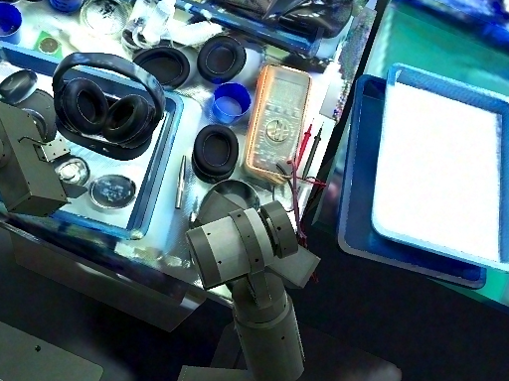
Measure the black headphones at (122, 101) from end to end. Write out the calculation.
Physical span ≈ 17.2 cm
Opposite edges: (51, 79), (163, 114)
Span in the image = √((163 − 51)² + (114 − 79)²) = 117 px
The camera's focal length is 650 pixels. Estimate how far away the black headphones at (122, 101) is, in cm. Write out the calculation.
Depth = focal length × physical span / span in the image = 650 × 17.2 / 117 = 95.6 cm
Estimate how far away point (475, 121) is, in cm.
118.1
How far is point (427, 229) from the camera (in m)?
1.083
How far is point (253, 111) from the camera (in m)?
1.132
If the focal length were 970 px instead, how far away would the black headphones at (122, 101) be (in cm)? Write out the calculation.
Depth = focal length × physical span / span in the image = 970 × 17.2 / 117 = 142.6 cm
